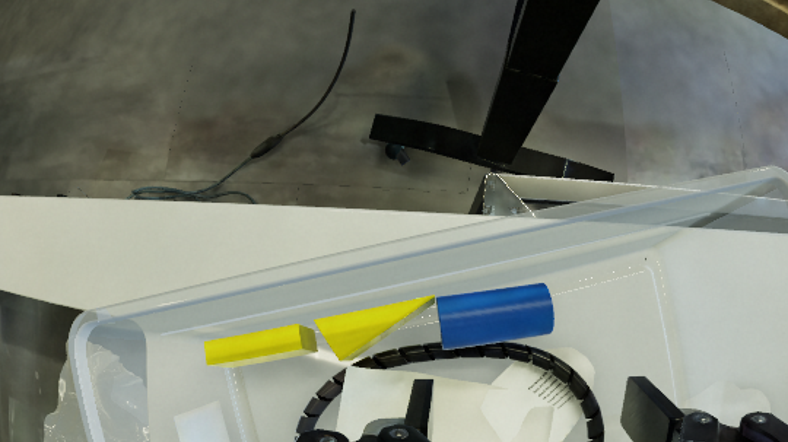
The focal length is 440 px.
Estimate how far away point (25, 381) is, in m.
0.371
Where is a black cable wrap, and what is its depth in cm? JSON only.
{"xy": [416, 350], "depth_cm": 23.3}
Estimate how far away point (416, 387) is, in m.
0.141
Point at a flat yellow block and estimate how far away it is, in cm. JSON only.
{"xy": [299, 334], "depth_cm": 21.3}
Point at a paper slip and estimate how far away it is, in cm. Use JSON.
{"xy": [499, 412], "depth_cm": 23.6}
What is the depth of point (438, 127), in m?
1.039
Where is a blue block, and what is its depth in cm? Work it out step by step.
Pixel: (499, 305)
Opposite edges: (439, 323), (552, 308)
Size in the image = sqrt((552 - 439)^2 + (323 - 308)^2) = 114 px
Physical size: about 5.9 cm
Depth = focal length * physical size / size in the image = 440 * 5.9 / 114 = 22.8 cm
